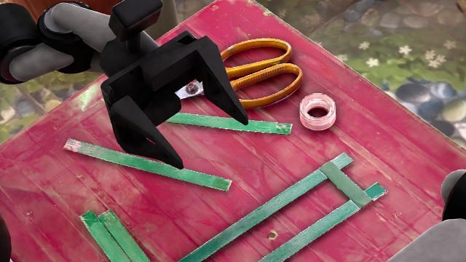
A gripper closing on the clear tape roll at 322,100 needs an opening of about 1.6 inches.
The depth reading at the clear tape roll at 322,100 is 40.4 inches.
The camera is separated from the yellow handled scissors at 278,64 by 42.5 inches.
